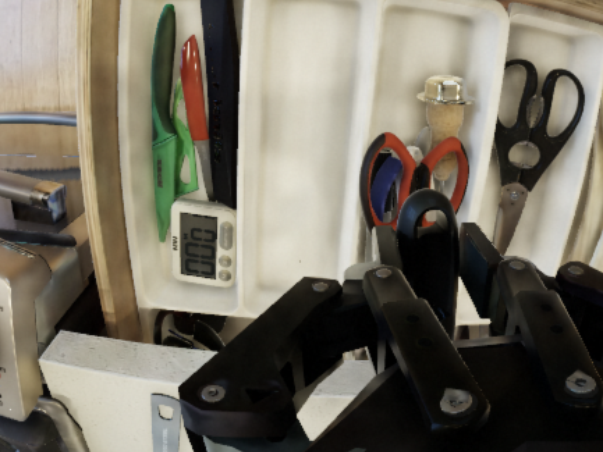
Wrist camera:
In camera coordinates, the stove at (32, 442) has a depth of 253 millimetres.
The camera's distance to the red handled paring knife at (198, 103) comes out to 340 millimetres.
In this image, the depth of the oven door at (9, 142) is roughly 720 millimetres.
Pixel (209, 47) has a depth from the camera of 319 millimetres.
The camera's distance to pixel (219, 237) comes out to 376 millimetres.
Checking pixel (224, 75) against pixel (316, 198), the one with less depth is pixel (224, 75).
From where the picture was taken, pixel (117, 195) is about 329 millimetres away.
